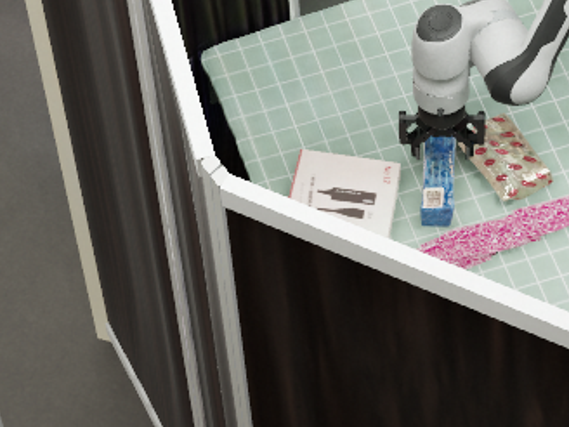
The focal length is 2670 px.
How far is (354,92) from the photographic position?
446.8 centimetres

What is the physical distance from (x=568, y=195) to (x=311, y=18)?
1.877 ft

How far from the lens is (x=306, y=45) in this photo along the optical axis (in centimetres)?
453.4

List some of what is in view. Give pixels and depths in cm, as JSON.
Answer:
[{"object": "blue box", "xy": [438, 183], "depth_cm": 428.7}, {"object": "pink patterned strip", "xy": [470, 236], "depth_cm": 427.0}, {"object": "shiny foil package", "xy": [523, 165], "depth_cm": 430.7}]

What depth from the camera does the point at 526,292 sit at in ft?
13.83

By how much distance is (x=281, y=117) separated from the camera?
444.7 cm

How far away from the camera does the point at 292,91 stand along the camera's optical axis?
4.48 m

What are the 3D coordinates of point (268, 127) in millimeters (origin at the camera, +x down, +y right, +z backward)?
(-143, -27, -4435)

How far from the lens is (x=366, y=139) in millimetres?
4410

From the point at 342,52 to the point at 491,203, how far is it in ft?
1.32

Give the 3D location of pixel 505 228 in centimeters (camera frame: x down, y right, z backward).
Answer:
(2.4, 35.5, -428.0)

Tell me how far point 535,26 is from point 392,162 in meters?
0.46

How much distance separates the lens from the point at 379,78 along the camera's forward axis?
14.710ft

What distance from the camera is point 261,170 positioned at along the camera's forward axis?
438.1cm

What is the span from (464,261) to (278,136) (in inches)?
15.76
